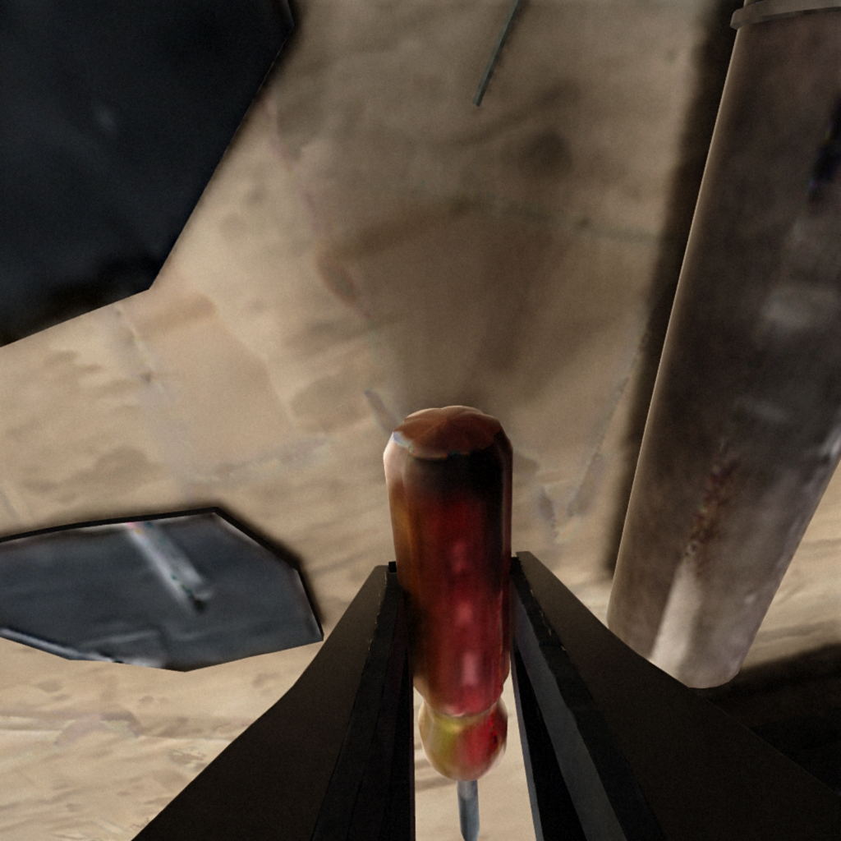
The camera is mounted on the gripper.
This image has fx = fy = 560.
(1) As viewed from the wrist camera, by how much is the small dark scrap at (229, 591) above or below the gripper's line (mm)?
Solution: down: 29
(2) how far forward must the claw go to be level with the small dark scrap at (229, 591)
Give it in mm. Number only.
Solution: 28
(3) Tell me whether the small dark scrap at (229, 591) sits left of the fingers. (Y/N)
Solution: Y
